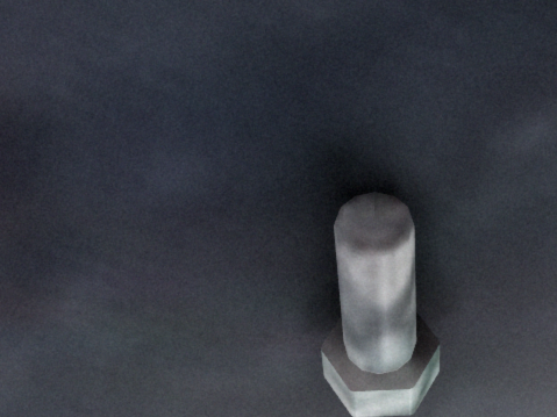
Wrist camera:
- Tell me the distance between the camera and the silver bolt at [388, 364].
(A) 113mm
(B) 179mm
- A
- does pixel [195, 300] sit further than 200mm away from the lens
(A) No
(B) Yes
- A
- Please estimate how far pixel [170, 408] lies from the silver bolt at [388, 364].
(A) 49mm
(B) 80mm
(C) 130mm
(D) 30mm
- D
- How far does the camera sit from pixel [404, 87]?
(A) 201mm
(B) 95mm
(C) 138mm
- B
